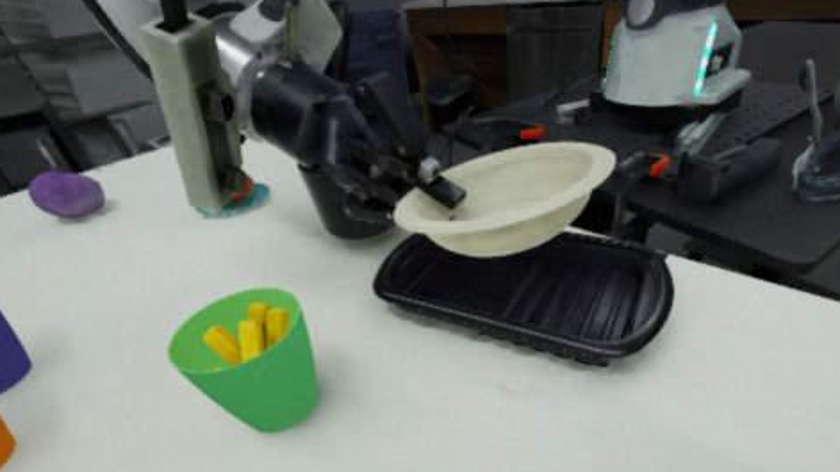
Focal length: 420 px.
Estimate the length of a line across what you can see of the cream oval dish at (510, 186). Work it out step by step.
Actual size ≈ 12.9 cm
Opposite edges: (415, 232), (613, 166)
Size in pixels = √((613 - 415)² + (232 - 166)²) = 209 px
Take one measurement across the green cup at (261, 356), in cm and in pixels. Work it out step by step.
Actual size ≈ 9.8 cm
Opposite edges: (207, 306), (313, 404)
Size in pixels = √((313 - 207)² + (404 - 306)²) = 144 px
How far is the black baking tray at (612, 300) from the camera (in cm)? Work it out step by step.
Actual size ≈ 25.1 cm
Opposite edges: (382, 265), (670, 313)
Size in pixels = √((670 - 382)² + (313 - 265)²) = 292 px
Depth = focal length · actual size / size in pixels = 420 · 25.1 / 292 = 36.1 cm
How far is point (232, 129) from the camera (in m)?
0.32
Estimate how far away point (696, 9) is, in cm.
50.1
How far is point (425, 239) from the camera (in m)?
0.43
